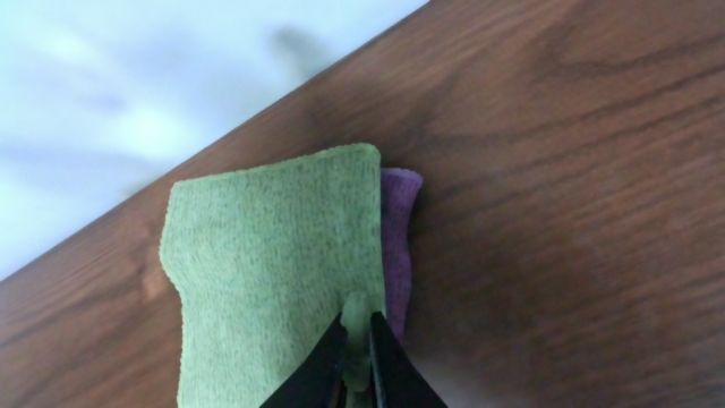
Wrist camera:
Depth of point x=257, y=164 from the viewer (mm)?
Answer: Point x=257, y=164 sits 170 mm from the camera.
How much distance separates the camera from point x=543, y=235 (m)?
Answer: The camera sees point x=543, y=235 at a depth of 0.103 m.
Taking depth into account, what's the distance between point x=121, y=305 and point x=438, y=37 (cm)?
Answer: A string stretched from point x=121, y=305 to point x=438, y=37 would measure 31.3 cm.
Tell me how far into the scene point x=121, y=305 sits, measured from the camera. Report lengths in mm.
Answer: Relative to the camera, point x=121, y=305 sits at a depth of 171 mm.
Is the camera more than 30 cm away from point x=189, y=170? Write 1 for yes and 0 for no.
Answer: 0
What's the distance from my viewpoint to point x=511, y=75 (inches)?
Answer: Seen from the camera, point x=511, y=75 lies at a depth of 5.1 in.
